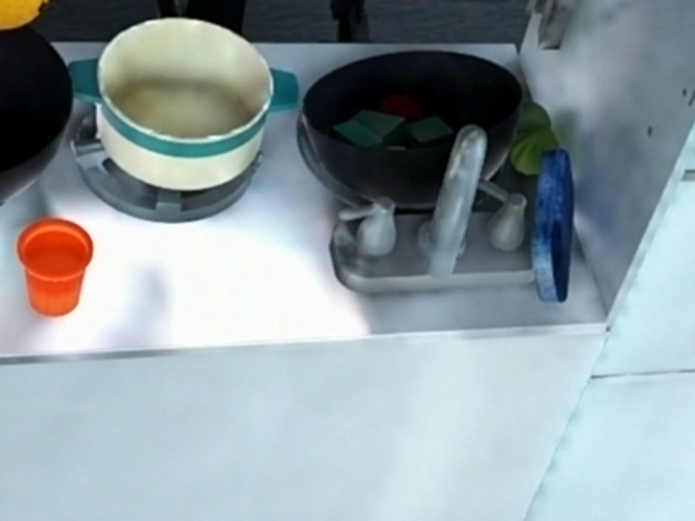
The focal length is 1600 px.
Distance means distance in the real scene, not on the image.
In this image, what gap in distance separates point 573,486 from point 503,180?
303mm

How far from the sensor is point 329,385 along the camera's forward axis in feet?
3.87

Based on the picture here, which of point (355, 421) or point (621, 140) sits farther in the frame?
point (355, 421)

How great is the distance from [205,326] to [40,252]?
0.400ft

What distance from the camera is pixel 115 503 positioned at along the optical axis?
125.3 cm

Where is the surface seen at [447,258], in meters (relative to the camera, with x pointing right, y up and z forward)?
(0.066, 0.001, 1.050)

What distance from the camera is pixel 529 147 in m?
1.24

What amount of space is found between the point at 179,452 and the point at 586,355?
316 millimetres

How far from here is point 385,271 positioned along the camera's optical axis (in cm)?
115.6

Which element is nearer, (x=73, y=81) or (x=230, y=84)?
(x=73, y=81)

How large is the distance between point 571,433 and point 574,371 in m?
0.11

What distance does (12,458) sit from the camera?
117.9 cm

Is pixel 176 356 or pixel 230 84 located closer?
pixel 176 356

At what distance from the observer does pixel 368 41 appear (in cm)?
186.3

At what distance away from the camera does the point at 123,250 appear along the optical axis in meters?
1.15

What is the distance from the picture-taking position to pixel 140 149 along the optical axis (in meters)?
1.13

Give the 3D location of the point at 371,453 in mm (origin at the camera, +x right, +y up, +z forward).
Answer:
(19, -153, 1264)
